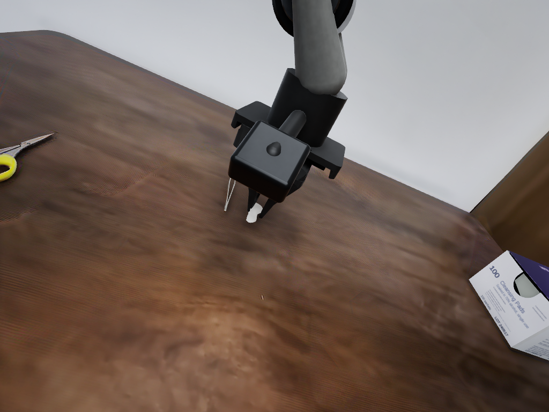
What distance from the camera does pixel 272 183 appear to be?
17.8cm

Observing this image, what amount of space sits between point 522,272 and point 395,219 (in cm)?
17.1

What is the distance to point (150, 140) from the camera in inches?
14.95

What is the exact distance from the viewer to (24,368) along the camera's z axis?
0.159 metres

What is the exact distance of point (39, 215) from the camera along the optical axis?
0.766ft

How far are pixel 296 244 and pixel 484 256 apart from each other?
0.380 m

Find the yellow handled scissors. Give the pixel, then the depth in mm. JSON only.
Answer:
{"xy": [6, 161], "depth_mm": 254}

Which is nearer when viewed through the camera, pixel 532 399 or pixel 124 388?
pixel 124 388

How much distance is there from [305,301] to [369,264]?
12.1 centimetres

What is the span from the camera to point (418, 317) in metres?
0.314

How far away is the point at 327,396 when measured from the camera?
211mm

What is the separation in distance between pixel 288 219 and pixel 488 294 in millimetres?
281

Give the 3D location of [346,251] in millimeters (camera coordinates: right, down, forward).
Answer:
(88, 55, 357)

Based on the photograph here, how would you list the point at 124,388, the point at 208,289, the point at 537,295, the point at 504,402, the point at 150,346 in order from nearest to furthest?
the point at 124,388
the point at 150,346
the point at 208,289
the point at 504,402
the point at 537,295

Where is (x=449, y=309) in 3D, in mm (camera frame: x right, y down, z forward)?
(208, 123, 347)

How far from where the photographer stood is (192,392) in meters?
0.180

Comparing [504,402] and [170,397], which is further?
[504,402]

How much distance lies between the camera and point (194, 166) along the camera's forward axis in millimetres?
372
